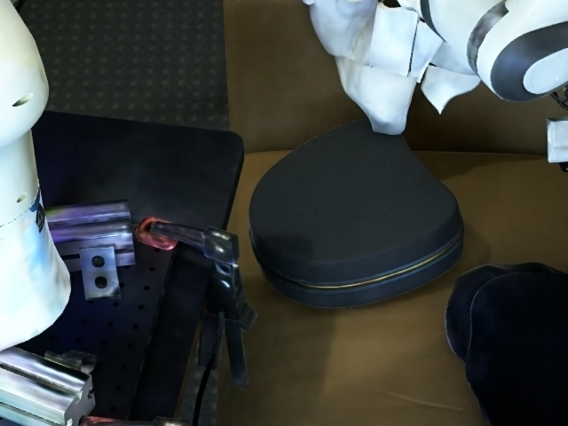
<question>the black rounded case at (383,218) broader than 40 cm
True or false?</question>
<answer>false</answer>
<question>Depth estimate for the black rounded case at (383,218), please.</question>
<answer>about 240 cm</answer>
